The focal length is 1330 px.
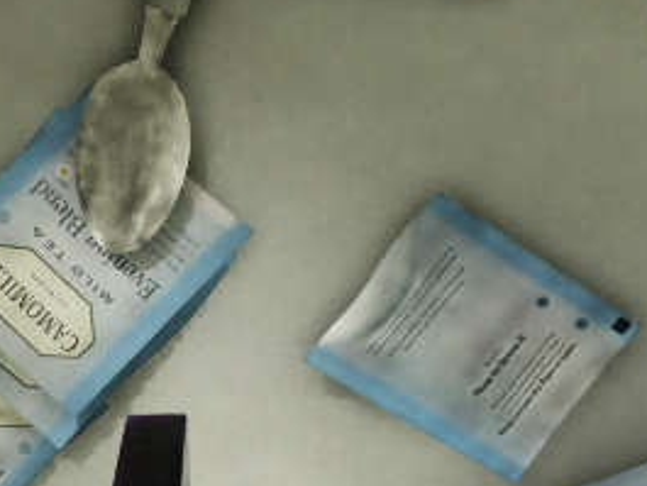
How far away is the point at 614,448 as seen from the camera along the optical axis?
0.425 metres

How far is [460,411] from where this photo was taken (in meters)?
0.416

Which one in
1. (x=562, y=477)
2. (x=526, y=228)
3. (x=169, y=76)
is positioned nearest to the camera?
(x=169, y=76)

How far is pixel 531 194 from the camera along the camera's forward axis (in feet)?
1.307

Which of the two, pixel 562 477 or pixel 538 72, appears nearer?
pixel 538 72

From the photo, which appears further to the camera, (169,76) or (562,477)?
(562,477)

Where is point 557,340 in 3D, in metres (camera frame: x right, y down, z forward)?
(0.071, 0.030, 0.408)

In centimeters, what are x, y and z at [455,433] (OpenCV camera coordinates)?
(4.1, 6.0, 41.9)

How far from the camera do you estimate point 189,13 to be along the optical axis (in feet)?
1.237

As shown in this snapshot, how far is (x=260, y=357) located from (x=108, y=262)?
57 mm

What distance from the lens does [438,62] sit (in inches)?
15.17

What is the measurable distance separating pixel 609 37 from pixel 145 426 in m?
0.272

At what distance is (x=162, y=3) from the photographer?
364 mm

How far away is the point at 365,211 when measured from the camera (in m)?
0.397

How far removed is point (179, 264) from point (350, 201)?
0.177 feet

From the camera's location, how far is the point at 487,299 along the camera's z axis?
40.3 cm

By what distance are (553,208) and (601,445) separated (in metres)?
0.081
